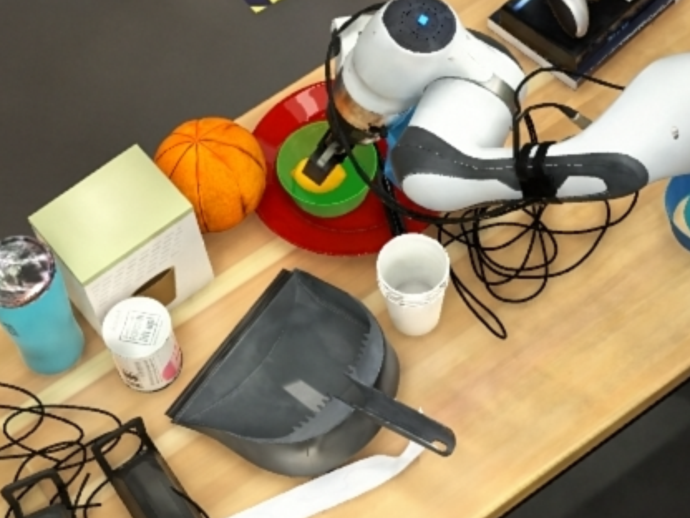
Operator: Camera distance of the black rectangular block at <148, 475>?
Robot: That's 1.60m.
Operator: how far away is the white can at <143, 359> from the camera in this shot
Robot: Roughly 1.66m from the viewpoint.
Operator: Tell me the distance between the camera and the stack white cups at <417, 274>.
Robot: Its depth is about 1.73m.
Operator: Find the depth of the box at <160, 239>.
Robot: It's about 1.66m away.
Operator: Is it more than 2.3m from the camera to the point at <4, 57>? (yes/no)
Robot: Yes
